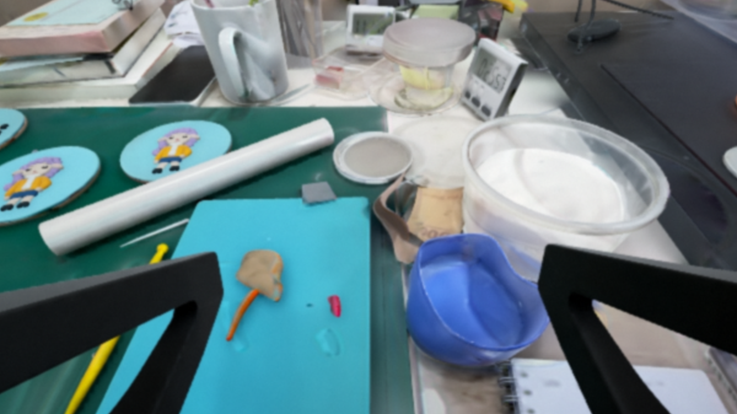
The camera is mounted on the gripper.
Q: What's the spatial distance between the white rolling pipe at x=173, y=189 and the blue plastic container at x=473, y=281, in centimetres?
A: 22.7
Q: how far between the dark work mat at x=682, y=93 and the white digital timer at x=500, y=79
(in centimetres)
A: 19.0
Q: Please report the distance between the lens and the blue plastic container at x=473, y=281. (in centimetres)
A: 23.3
